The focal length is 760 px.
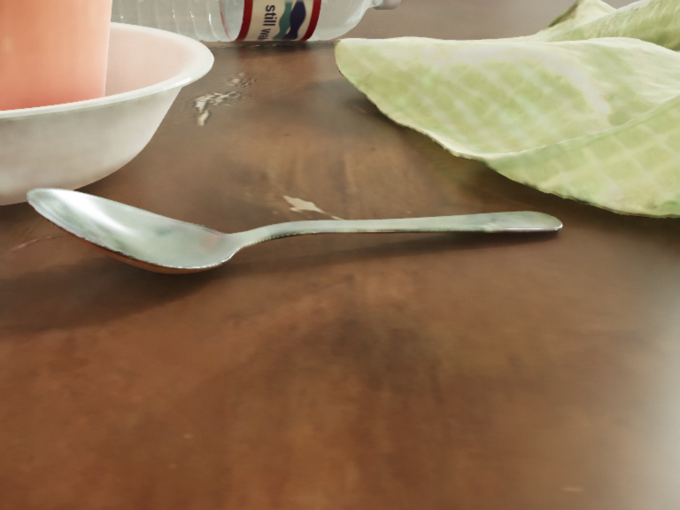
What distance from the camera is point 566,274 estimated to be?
0.183 m

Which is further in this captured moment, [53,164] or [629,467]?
[53,164]

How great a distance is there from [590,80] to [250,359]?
0.182 metres

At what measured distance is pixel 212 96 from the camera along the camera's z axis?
0.320m

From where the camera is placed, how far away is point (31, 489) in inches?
4.40

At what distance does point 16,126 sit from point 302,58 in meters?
0.243

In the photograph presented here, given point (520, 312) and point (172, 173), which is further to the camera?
point (172, 173)

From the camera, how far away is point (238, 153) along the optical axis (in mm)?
255

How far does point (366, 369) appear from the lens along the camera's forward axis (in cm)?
14.3

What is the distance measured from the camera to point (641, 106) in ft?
0.839

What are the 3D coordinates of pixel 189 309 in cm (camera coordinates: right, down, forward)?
(-3.2, 1.2, 16.1)

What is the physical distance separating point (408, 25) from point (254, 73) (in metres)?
0.186

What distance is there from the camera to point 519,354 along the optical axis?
0.150 m

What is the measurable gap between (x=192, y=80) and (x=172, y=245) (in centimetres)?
5.0

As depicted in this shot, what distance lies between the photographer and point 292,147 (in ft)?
0.863

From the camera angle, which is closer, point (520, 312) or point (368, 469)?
point (368, 469)

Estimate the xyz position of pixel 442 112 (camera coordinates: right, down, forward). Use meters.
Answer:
(0.039, -0.054, 0.289)
